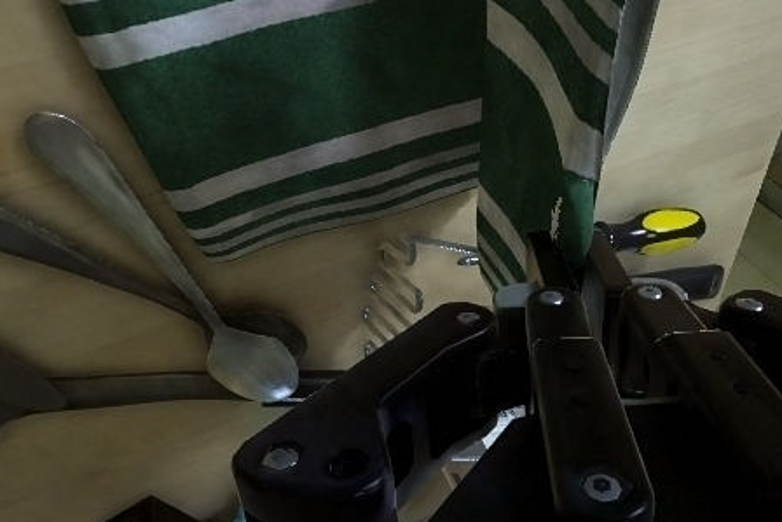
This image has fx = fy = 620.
TCP to the spoon located at <264, 369>, side/vertical/depth components? In mm, please.
Move the gripper 130 mm to the left, 120 mm down and 125 mm forward.
